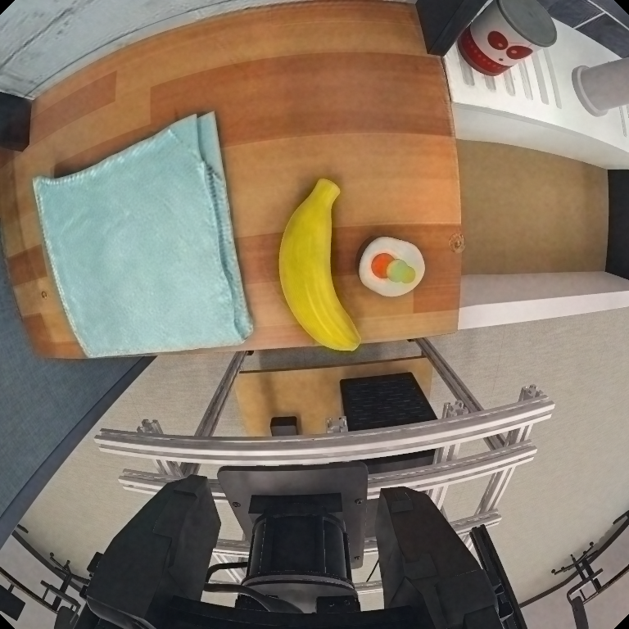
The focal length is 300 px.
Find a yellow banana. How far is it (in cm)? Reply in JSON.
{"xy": [310, 261], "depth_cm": 15.5}
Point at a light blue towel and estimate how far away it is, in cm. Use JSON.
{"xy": [169, 247], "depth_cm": 16.9}
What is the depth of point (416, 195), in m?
0.170
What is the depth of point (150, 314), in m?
0.183
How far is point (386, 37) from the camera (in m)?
0.133
